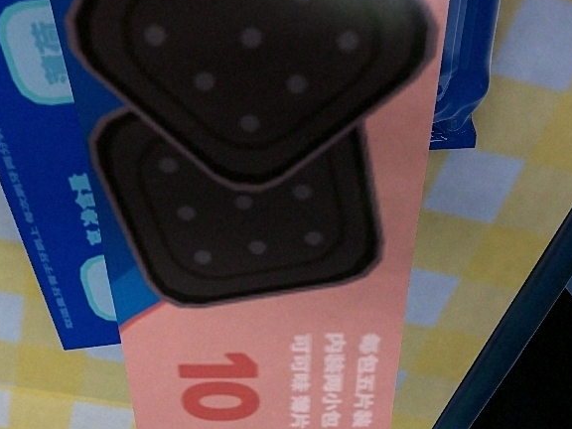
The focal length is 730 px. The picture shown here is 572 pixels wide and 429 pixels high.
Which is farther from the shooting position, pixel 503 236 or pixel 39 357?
pixel 39 357

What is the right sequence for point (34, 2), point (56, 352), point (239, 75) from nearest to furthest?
point (239, 75)
point (34, 2)
point (56, 352)

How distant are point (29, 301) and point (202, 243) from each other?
20.1 cm

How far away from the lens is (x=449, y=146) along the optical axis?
0.778 feet

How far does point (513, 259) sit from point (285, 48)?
21.8 centimetres

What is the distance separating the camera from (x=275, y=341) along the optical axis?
0.420ft

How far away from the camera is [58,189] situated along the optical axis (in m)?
0.210

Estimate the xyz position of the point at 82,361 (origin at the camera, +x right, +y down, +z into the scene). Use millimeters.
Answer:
(-88, 64, 312)

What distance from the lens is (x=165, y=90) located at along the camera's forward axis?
0.099m

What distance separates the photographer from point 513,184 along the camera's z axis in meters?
0.271

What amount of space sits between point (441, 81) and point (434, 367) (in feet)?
0.535

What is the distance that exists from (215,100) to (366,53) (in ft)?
0.069

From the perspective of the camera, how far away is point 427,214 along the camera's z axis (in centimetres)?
27.7

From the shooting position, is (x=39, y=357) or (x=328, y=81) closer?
(x=328, y=81)

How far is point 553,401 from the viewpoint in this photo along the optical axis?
0.457 m

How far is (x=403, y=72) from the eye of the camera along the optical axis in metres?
0.098

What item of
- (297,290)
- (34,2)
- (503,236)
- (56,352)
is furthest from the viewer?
(56,352)

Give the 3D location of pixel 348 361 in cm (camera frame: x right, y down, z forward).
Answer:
(1.1, 2.6, 13.1)

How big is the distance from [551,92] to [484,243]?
0.064 meters

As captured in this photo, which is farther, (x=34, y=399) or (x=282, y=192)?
(x=34, y=399)

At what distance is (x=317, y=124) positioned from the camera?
10.2cm

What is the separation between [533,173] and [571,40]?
5.0cm

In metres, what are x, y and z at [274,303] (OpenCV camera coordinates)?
(-0.002, 0.015, 0.123)
